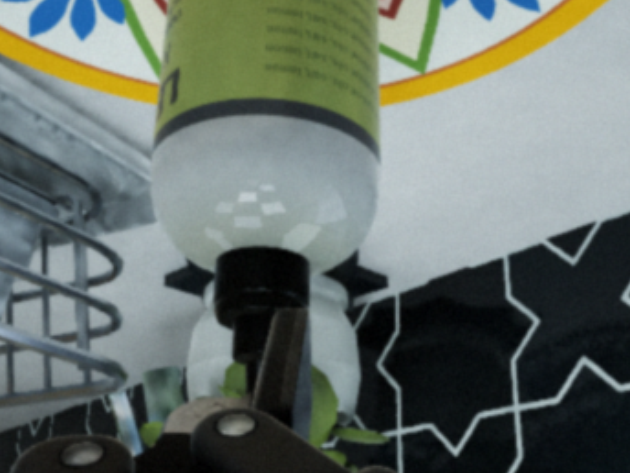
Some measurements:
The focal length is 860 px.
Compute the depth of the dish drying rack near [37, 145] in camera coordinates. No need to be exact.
~45 centimetres

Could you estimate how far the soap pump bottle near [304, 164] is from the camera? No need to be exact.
~23 centimetres

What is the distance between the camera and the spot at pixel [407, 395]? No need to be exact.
~62 centimetres

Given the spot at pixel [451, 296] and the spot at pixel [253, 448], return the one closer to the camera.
the spot at pixel [253, 448]

